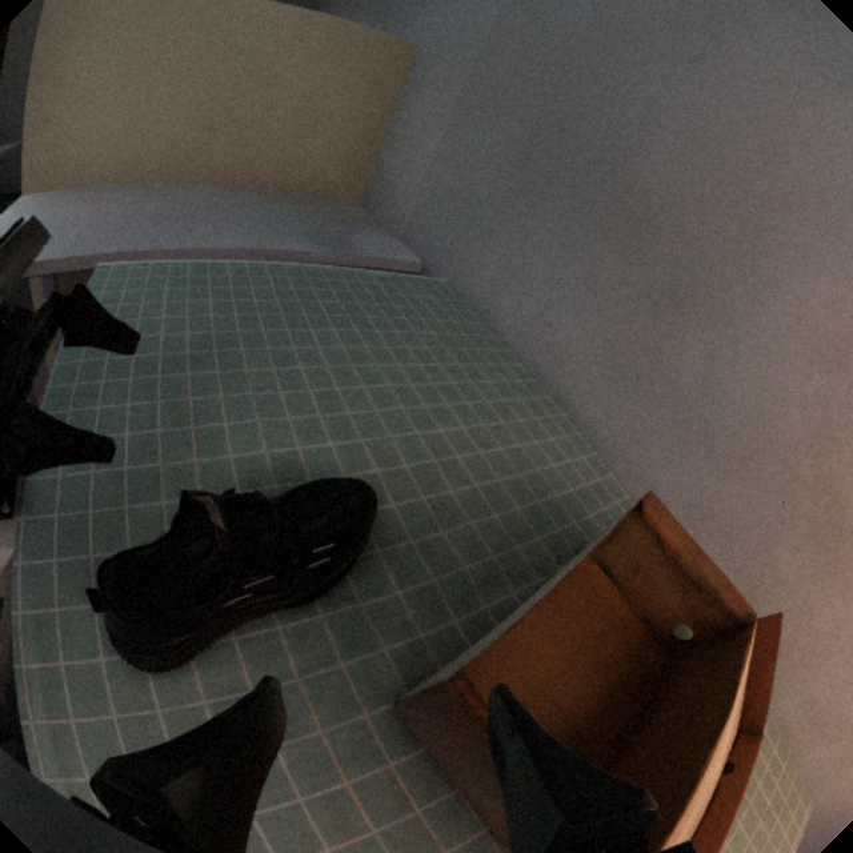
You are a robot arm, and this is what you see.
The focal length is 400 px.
> fingertips to the black shoe located at (144, 596), forward component along the approach axis only?
[1] 10 inches
[2] 4 inches
[3] 2 inches
[4] 20 inches
2
> Please state the horizontal and vertical adjustment that aligns the gripper's axis with pixel (385, 836).
[1] 1 inch left, 8 inches down
[2] 1 inch left, 8 inches up
1
> What is the separation between the fingertips and pixel (540, 551)?
[1] 9 inches
[2] 15 inches
2
